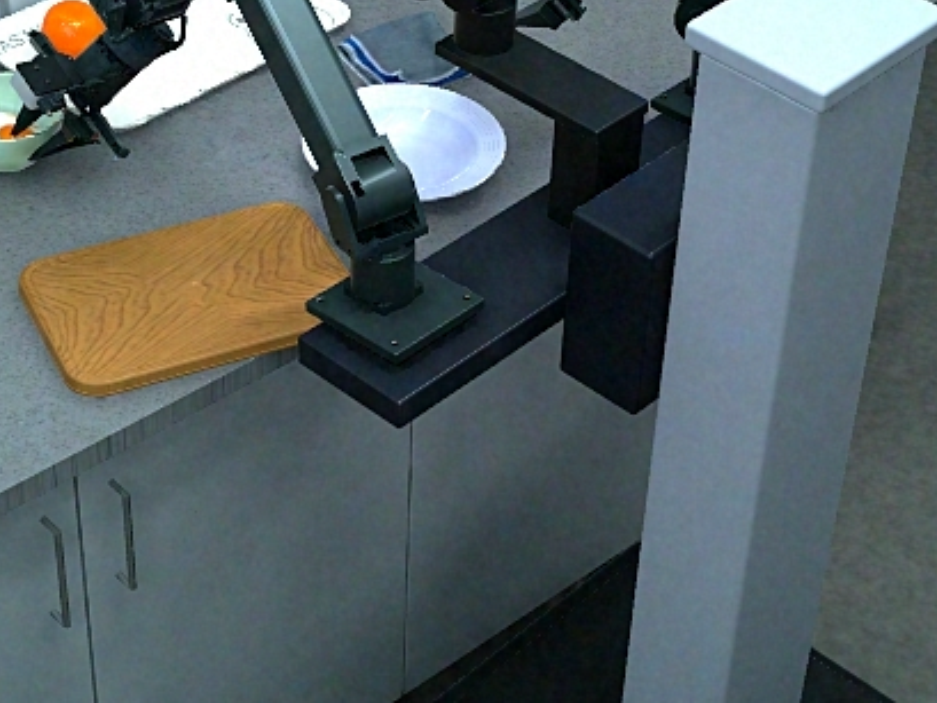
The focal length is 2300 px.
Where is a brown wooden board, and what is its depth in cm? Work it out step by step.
Pixel: (163, 294)
Endpoints: (39, 336), (341, 260)
Size in the image = √((341 − 39)² + (336 − 260)²) = 311 px
Actual size ≈ 32.1 cm
Distance = focal length × actual size / size in the image = 2300 × 32.1 / 311 = 237.4 cm
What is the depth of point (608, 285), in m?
2.175
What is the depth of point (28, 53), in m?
2.696
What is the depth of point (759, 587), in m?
2.322
